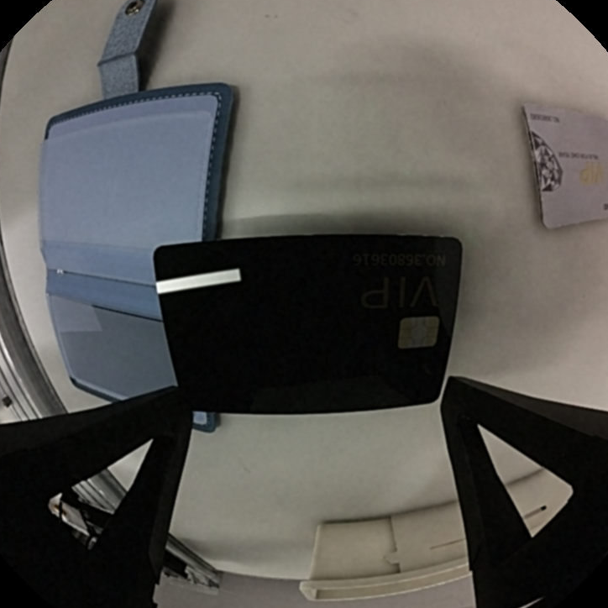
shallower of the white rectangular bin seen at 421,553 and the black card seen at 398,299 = The black card
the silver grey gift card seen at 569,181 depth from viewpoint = 0.071 meters
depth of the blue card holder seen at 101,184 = 0.077 meters
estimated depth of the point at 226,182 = 0.087 meters
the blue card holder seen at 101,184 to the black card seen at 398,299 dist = 0.113 meters
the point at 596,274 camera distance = 0.088 meters
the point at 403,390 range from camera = 0.078 meters
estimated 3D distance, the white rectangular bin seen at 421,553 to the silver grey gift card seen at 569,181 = 0.248 meters
